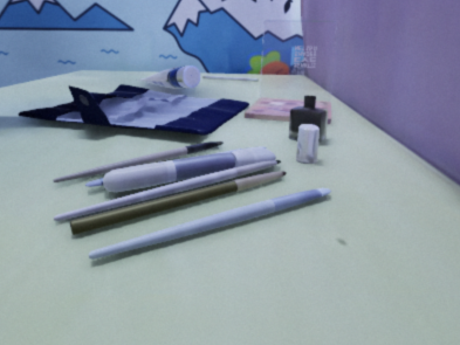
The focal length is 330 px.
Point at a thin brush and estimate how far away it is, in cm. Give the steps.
Position in the image: (245, 170)
Edge pixels: (54, 218), (280, 161)
Apparent size = √((280 − 54)² + (218 − 161)²) = 233 px
True size ≈ 15.6 cm
Depth = focal length × true size ÷ apparent size = 330 × 15.6 ÷ 233 = 22.1 cm
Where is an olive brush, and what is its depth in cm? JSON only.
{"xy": [116, 215], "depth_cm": 17.6}
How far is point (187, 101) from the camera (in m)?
0.482
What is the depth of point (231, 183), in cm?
21.5
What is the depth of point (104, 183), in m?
0.206
